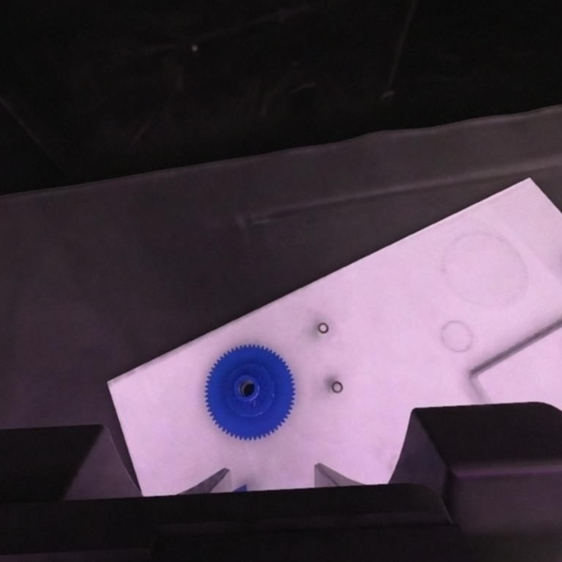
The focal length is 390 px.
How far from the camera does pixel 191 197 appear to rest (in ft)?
1.09

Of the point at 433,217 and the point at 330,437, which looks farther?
the point at 433,217

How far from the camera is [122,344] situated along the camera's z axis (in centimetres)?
29.5

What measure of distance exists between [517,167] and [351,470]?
0.968 ft

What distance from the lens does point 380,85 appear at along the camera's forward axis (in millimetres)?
933

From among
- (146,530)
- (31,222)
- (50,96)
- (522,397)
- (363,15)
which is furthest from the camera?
(363,15)

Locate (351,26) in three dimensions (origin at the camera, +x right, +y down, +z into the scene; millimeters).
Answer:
(141, -514, 747)

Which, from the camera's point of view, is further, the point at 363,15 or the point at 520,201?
the point at 363,15

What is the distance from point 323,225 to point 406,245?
0.228 feet

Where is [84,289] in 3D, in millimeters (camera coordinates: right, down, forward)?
(-159, 6, 308)

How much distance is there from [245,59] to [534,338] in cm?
67.6

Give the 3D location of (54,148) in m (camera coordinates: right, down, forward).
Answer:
(-0.452, -0.266, 0.741)

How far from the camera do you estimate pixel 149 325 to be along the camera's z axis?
29.9 centimetres

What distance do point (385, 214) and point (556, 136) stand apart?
188 millimetres

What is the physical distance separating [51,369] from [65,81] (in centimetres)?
55.9

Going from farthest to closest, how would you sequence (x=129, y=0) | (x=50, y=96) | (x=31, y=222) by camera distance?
(x=50, y=96)
(x=129, y=0)
(x=31, y=222)

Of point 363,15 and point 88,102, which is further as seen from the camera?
point 363,15

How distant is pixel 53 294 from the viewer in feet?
1.00

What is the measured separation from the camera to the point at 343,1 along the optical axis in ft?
2.25

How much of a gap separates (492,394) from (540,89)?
1.11m

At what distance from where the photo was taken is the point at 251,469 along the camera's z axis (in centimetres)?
26.4

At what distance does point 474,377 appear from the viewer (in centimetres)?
27.7

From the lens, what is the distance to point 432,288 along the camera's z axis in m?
0.31
